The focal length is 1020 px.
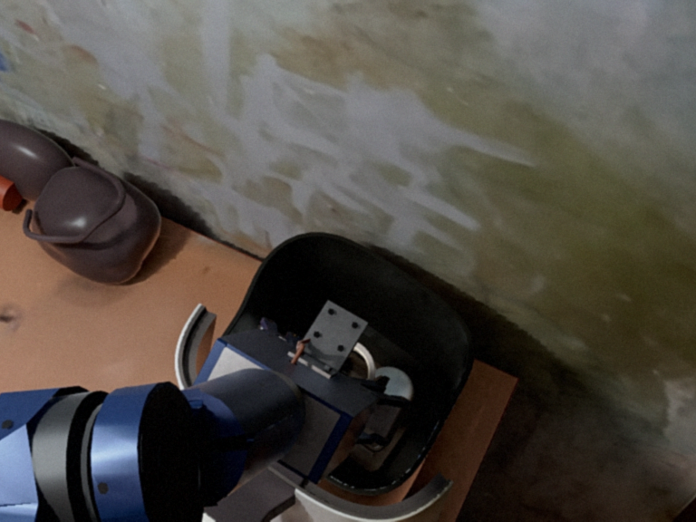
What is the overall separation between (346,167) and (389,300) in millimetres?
114

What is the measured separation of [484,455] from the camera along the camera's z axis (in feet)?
2.518

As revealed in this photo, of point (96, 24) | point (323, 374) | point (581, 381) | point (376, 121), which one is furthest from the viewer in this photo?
point (581, 381)

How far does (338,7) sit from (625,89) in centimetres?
16.6

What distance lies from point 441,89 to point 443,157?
63mm

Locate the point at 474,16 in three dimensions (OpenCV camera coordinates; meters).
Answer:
(0.067, -0.129, 0.539)

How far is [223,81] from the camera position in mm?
692

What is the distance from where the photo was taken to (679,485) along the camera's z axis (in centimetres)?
87.7

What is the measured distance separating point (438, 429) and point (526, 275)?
0.129m

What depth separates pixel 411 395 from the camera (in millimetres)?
760

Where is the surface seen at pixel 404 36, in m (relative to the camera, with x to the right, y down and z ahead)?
(0.032, -0.126, 0.575)

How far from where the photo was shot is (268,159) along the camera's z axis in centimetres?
74.8

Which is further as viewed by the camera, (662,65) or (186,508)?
(662,65)

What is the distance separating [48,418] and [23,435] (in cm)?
1.1

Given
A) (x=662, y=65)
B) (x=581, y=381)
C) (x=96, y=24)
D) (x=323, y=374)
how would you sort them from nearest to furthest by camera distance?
(x=662, y=65)
(x=323, y=374)
(x=96, y=24)
(x=581, y=381)

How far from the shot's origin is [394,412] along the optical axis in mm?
631

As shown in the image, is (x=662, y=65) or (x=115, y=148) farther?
(x=115, y=148)

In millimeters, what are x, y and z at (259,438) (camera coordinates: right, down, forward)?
(-37, 74, 426)

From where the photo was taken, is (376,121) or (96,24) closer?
(376,121)

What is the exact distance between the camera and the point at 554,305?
0.735 meters

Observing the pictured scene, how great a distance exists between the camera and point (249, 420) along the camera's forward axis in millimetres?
420

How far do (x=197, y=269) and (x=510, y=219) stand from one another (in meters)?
0.286

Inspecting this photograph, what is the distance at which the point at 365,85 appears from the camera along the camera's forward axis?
2.056 ft
